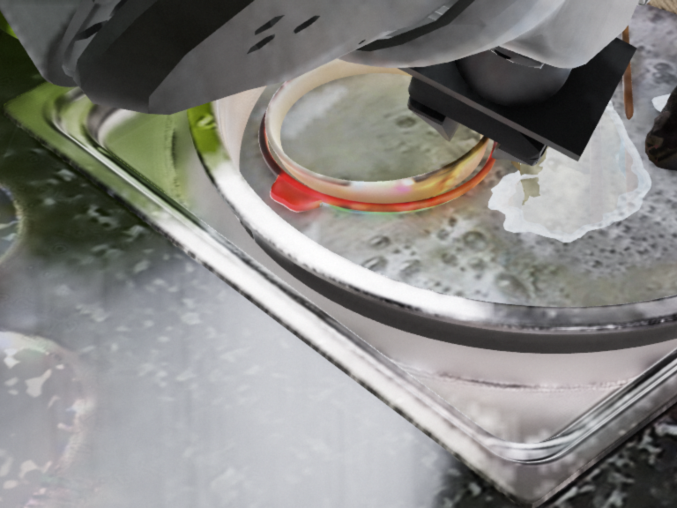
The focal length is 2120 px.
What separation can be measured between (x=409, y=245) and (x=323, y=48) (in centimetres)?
51.8

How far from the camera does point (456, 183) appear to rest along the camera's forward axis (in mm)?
1078

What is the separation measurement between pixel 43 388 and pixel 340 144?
0.825 ft

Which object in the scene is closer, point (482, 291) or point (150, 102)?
point (150, 102)

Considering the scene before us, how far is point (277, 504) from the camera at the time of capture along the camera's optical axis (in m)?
0.869

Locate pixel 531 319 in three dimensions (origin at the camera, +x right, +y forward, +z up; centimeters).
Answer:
(8.5, 93.3, -2.9)

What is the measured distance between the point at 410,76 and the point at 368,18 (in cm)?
61.9

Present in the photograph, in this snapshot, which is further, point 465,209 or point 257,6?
point 465,209

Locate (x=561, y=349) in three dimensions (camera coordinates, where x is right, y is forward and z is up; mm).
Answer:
(102, 968, -44)

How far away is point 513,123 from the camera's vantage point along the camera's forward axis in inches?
38.82

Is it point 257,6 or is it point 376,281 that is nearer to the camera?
point 257,6

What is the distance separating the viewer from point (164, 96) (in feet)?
1.531

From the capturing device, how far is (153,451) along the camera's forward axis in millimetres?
892

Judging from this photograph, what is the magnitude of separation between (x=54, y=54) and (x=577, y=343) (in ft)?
1.794

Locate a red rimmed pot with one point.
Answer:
(281, 189)

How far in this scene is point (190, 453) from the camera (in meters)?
0.891

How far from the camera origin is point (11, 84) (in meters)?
1.083

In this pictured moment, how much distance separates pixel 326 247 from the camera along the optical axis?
3.427ft
